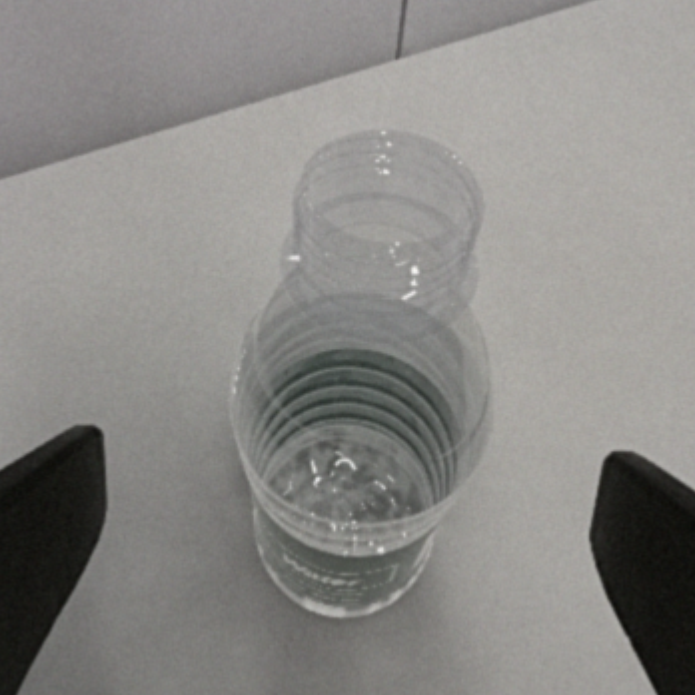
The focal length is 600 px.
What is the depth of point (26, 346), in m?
0.266
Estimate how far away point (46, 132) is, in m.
0.351
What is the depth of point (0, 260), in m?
0.298
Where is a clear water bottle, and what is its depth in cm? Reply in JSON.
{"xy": [348, 468], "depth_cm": 11.2}
